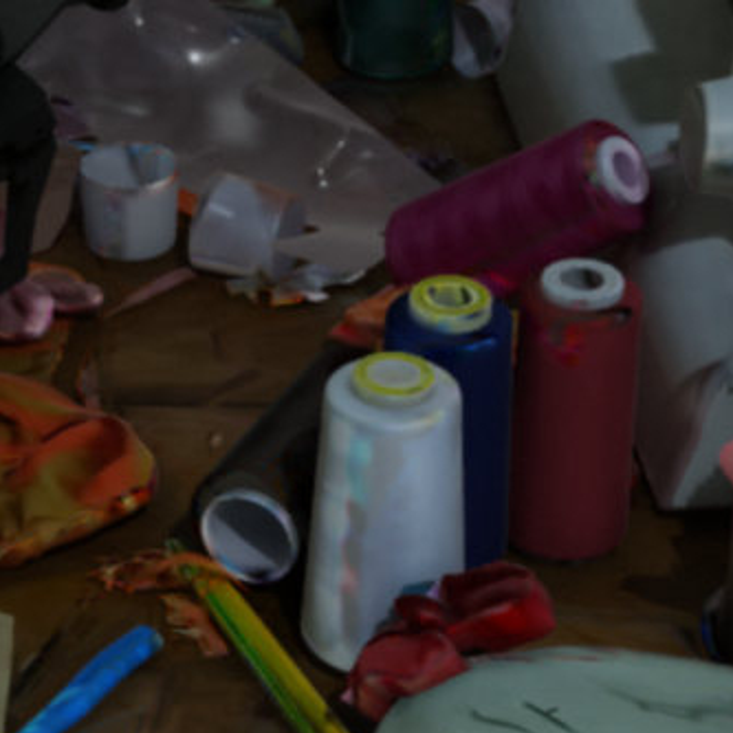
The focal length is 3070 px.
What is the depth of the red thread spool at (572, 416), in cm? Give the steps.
Actual size ~ 11.6 cm
Opposite edges: (562, 565), (583, 259)
Apparent size = sqrt((583 - 562)**2 + (565 - 259)**2) = 307 px
Distance from the camera = focal length * actual size / apparent size = 3070 * 11.6 / 307 = 116.0 cm
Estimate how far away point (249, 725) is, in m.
1.07
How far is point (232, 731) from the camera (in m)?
1.07
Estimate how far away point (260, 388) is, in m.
1.25
